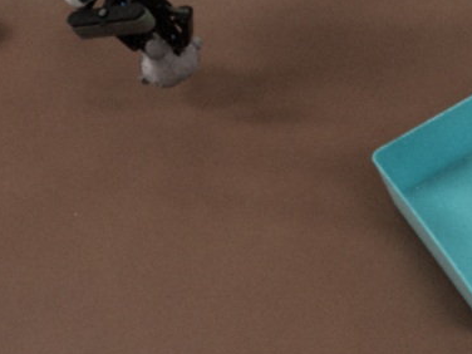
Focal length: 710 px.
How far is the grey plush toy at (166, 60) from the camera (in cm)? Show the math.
Physical span ≈ 9.2 cm
Edge pixels: (139, 59), (198, 63)
Span in the image = sqrt((198 - 139)^2 + (63 - 59)^2) = 59 px
Depth = focal length * physical span / span in the image = 710 * 9.2 / 59 = 110.7 cm
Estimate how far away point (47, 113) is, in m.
1.288
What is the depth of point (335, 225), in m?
0.943
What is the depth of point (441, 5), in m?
1.113
